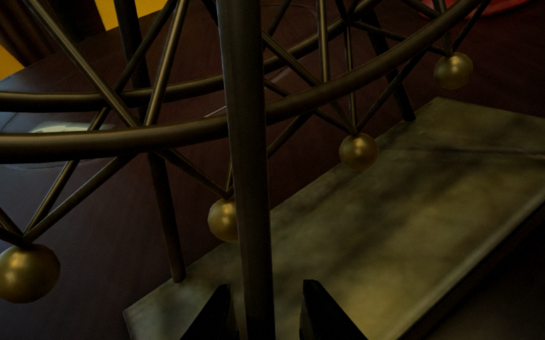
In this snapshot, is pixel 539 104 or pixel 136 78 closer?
pixel 136 78

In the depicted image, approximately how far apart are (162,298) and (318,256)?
7.0 centimetres

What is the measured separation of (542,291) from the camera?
0.131 meters

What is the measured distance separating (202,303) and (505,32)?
12.68 inches

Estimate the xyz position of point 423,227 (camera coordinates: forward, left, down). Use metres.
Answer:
(0.143, -0.061, 0.023)

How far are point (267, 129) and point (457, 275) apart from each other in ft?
0.624

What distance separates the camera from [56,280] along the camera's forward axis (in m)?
0.083

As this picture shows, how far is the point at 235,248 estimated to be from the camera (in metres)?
0.165

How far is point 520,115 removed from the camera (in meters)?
0.183

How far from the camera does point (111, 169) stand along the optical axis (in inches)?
2.70

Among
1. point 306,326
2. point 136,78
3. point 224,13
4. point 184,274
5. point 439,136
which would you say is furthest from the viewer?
point 439,136

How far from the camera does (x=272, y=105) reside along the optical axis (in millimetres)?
77

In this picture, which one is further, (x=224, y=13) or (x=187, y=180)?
(x=187, y=180)

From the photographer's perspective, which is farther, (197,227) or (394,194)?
(197,227)

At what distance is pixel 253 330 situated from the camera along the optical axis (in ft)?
0.258

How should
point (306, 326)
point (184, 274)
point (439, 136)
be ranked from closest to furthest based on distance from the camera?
1. point (306, 326)
2. point (184, 274)
3. point (439, 136)

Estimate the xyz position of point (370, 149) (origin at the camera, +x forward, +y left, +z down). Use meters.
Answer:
(0.122, -0.034, -0.007)

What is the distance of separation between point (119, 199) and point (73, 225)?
35 mm

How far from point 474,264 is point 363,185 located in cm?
6.2

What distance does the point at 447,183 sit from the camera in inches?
6.26

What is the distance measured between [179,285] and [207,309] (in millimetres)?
84

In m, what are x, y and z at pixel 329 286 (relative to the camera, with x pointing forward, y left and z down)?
(0.134, -0.022, 0.044)

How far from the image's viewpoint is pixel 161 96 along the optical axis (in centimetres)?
6.9
